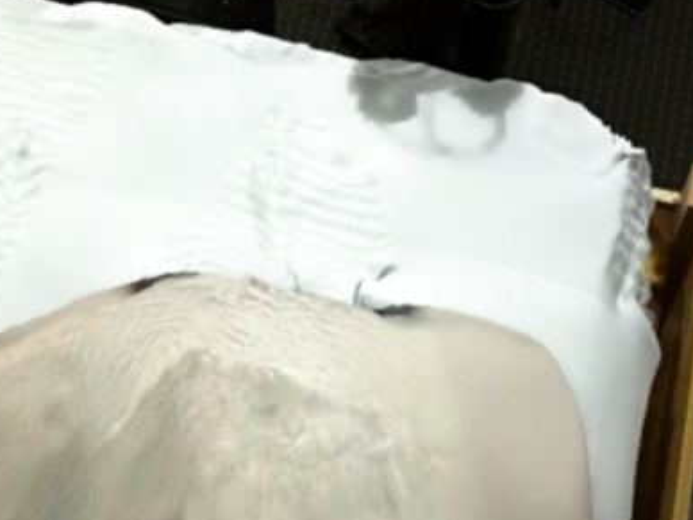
<question>What's the depth of the point at column 336, row 33 in this frame (m)?</question>
<answer>About 3.42 m.</answer>
<question>How far does the point at column 147, row 102 lie from the point of view of this shot (m)?</question>
<answer>About 2.02 m.</answer>
<question>what depth is the point at column 558, row 238 at
Answer in m.</question>
<answer>About 1.94 m.</answer>
<question>Find the real distance, not the image one, between the point at column 558, row 238 and the point at column 81, row 265. Answer in m.</question>
<answer>About 0.54 m.</answer>
